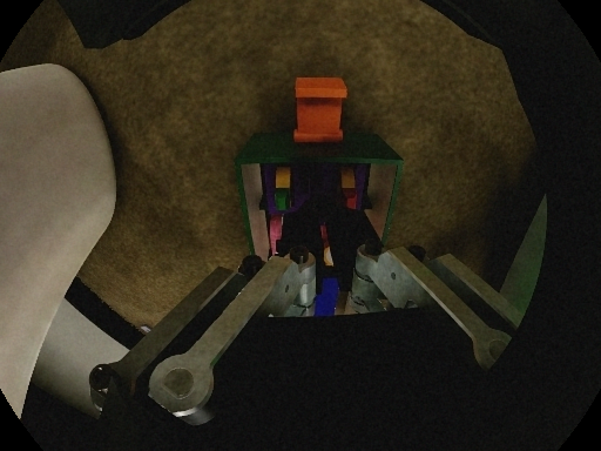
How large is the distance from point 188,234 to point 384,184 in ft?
0.594

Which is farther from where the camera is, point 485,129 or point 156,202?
point 156,202

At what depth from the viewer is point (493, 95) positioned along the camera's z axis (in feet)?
0.409

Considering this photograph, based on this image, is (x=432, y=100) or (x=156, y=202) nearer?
(x=432, y=100)

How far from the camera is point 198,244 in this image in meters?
0.220

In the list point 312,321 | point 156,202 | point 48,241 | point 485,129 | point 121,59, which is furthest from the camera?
point 156,202

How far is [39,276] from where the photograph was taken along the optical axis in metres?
0.078

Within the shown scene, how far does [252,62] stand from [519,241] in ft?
1.179

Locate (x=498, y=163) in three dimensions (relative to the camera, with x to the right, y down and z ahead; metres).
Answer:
(0.185, -0.058, 0.160)

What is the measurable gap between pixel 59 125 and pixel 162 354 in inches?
6.92

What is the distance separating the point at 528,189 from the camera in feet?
0.566

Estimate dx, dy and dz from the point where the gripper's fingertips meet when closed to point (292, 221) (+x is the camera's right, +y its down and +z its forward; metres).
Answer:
(-0.012, 0.011, -0.042)

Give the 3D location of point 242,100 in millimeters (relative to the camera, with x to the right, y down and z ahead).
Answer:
(-40, -85, 142)

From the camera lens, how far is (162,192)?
0.184m

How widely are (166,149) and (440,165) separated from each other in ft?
0.734

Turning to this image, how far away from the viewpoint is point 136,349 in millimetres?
30

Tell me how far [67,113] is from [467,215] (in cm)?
35.7

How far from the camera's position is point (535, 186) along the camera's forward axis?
6.65 inches

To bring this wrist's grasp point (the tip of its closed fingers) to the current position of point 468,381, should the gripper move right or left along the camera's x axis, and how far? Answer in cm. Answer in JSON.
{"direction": "right", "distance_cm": 1.9}

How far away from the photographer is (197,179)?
17.7 centimetres

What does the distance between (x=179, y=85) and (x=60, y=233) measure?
0.133 metres

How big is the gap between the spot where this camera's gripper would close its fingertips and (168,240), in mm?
172

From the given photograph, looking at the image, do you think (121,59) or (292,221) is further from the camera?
(121,59)

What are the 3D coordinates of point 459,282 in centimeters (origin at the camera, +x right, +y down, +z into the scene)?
(3.6, 1.3, 4.4)

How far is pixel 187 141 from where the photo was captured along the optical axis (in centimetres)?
15.8

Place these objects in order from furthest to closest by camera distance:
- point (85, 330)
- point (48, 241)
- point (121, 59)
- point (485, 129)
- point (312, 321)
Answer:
point (85, 330) > point (485, 129) > point (121, 59) > point (48, 241) > point (312, 321)

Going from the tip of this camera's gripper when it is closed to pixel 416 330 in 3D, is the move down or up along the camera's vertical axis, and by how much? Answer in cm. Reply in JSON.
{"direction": "down", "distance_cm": 3.4}
